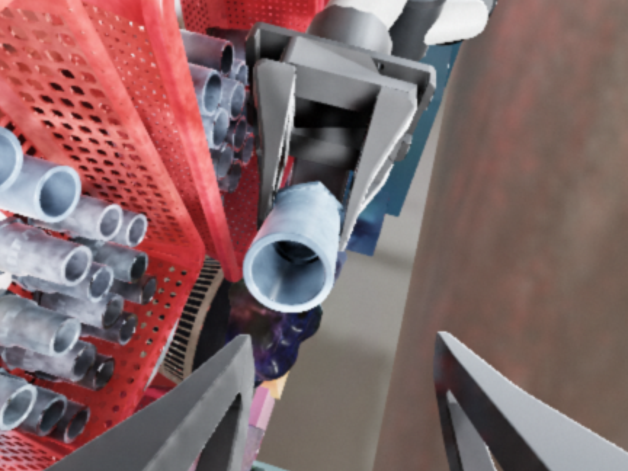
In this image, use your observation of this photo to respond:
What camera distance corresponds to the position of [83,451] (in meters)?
0.06

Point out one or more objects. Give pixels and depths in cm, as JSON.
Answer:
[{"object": "grey hex-ended fitting", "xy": [282, 259], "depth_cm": 19.1}]

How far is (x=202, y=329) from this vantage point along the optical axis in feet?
1.70

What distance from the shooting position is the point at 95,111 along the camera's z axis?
26.2 cm

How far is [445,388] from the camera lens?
0.10 metres

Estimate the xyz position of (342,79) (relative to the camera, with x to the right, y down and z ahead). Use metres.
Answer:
(0.015, -0.077, 0.208)

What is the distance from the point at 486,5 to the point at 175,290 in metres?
0.36

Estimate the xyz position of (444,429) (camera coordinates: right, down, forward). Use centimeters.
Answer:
(3.2, 4.8, 10.3)

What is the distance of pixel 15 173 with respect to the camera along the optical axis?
0.724 ft

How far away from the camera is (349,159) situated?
25.6cm

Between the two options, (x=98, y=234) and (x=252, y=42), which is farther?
(x=98, y=234)

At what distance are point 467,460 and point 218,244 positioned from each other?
1.078 ft

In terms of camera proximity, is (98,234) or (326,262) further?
(98,234)

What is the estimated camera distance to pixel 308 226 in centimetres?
15.9

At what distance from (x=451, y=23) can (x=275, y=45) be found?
14.2 cm

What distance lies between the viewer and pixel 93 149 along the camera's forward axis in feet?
0.98

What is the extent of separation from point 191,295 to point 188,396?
47.5 cm

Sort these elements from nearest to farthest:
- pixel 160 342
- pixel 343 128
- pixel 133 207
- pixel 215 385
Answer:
pixel 215 385 → pixel 343 128 → pixel 133 207 → pixel 160 342
